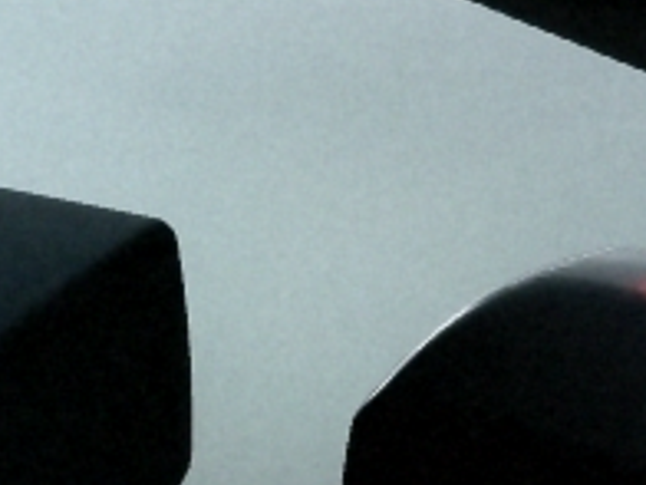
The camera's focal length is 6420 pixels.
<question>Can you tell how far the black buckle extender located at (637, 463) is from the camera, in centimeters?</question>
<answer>54.5</answer>
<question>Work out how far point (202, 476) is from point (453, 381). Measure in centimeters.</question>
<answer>5.7</answer>
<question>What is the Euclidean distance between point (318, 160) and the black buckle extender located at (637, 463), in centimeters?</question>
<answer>16.6</answer>
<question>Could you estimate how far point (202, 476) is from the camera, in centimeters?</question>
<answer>61.2</answer>
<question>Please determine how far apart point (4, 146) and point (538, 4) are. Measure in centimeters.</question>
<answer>30.4</answer>
